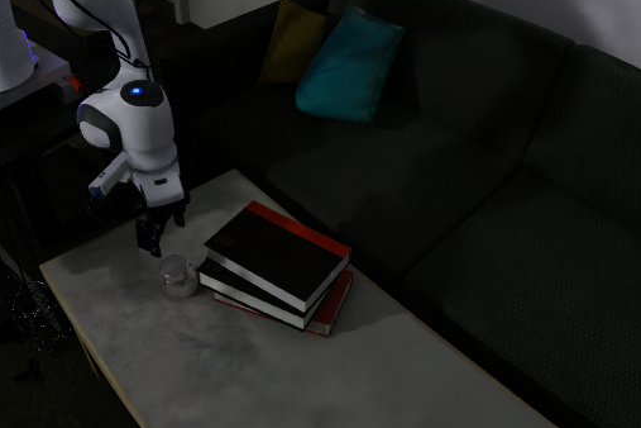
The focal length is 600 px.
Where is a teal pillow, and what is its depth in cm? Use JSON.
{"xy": [357, 67], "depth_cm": 163.9}
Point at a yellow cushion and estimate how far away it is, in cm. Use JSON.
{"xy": [293, 38], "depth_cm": 177.7}
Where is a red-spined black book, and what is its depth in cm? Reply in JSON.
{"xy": [240, 251], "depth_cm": 112.1}
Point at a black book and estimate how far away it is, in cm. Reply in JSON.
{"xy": [272, 309], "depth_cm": 109.0}
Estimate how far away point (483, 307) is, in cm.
118.6
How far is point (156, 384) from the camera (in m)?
1.018
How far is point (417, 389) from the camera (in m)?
1.001
